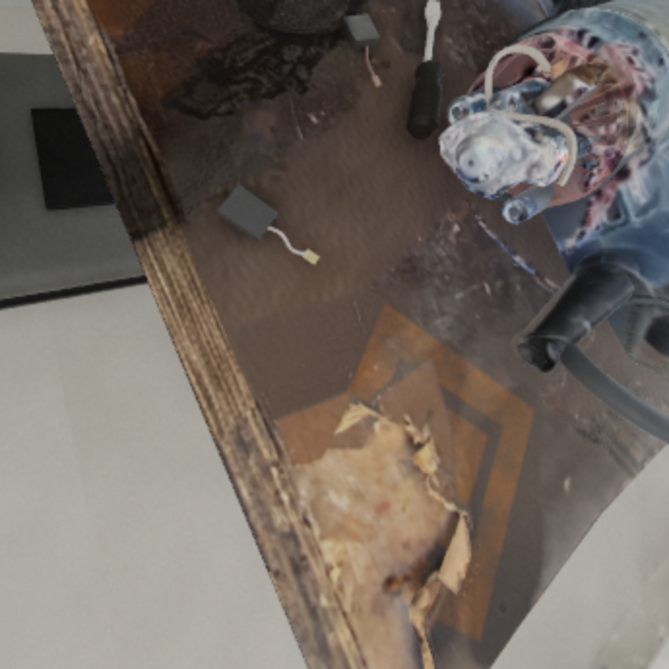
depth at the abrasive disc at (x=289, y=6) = 126 mm
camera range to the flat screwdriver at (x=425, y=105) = 140 mm
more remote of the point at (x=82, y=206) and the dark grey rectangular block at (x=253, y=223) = the point at (x=82, y=206)
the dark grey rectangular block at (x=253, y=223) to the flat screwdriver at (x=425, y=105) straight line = 113 mm
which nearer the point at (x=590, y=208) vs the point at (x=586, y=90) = the point at (x=586, y=90)
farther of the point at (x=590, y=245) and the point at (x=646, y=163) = the point at (x=590, y=245)
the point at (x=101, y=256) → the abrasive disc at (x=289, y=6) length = 580 mm
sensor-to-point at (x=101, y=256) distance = 533 mm
